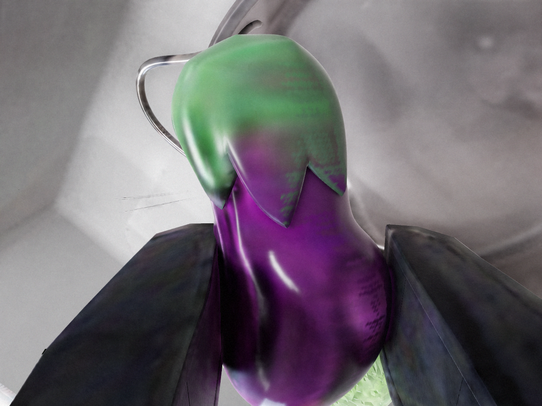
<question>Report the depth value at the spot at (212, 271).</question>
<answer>about 0.061 m</answer>
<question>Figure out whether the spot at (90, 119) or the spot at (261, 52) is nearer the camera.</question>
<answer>the spot at (261, 52)</answer>
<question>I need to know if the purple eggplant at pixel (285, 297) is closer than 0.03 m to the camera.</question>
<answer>no</answer>
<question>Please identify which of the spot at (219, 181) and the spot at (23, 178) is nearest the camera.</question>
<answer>the spot at (219, 181)</answer>
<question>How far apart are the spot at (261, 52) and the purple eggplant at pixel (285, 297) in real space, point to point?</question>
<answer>about 0.034 m</answer>
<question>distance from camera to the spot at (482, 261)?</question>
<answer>about 0.066 m</answer>
